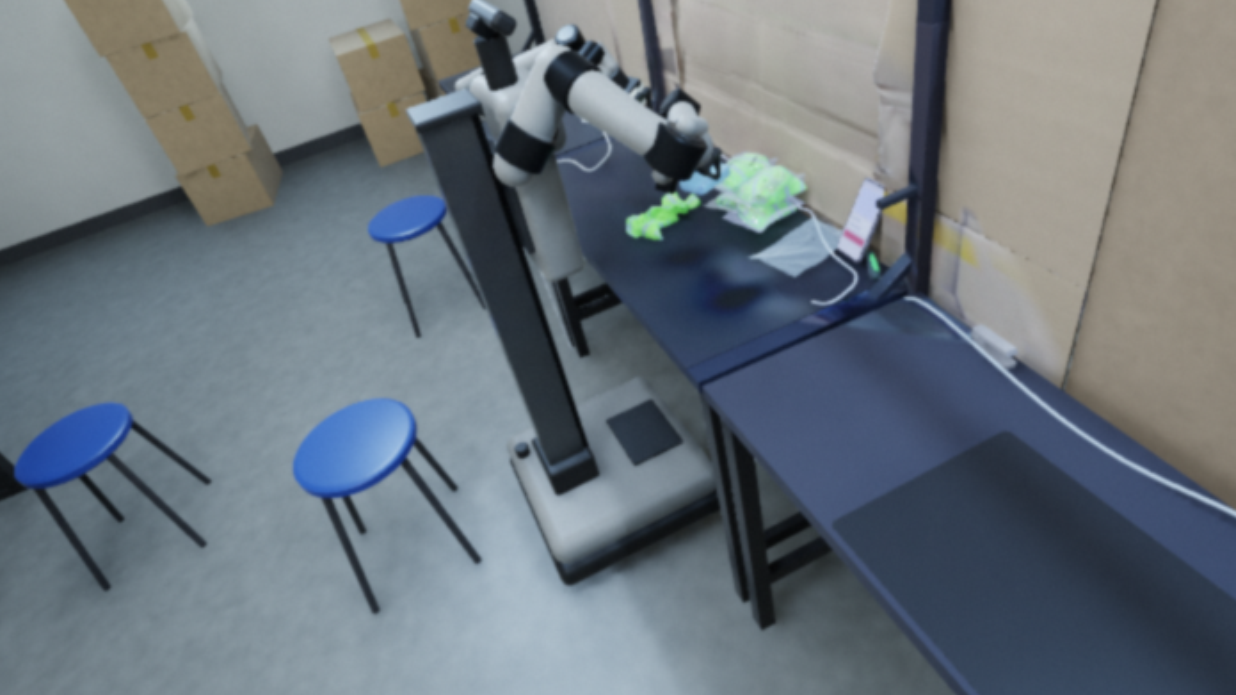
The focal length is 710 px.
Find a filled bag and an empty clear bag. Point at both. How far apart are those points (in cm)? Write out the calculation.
Filled bag: at (774, 192), depth ~ 163.0 cm
Empty clear bag: at (802, 253), depth ~ 152.6 cm
Difference in the image plane ~ 15.2 cm
Depth difference = 163.0 - 152.6 = 10.4 cm
Straight-line distance = sqrt(difference in the image plane**2 + depth difference**2) = sqrt(15.2**2 + 10.4**2) = 18.4 cm
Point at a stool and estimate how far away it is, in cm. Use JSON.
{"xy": [363, 448], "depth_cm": 179.5}
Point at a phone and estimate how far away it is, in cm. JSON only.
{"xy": [850, 237], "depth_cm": 148.7}
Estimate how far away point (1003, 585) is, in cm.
89.7
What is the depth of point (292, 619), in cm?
199.4
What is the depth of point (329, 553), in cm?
215.0
